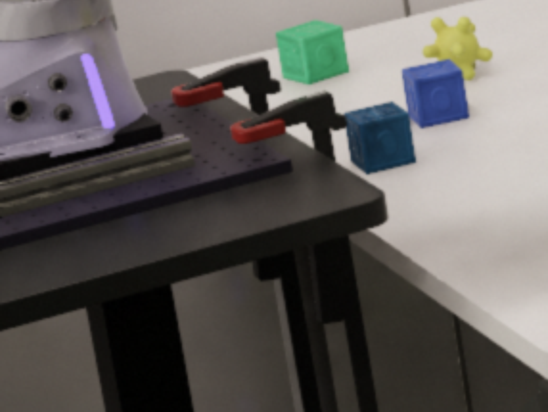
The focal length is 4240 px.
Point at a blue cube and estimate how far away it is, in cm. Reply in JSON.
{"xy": [441, 106], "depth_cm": 442.7}
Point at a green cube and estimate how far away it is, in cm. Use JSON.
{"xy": [307, 45], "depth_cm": 463.7}
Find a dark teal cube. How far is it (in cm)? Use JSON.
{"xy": [384, 133], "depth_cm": 429.0}
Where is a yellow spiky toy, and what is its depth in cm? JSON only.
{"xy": [460, 46], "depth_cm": 455.5}
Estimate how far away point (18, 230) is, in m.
3.876
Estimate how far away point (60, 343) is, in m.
4.784
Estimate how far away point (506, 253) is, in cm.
399.0
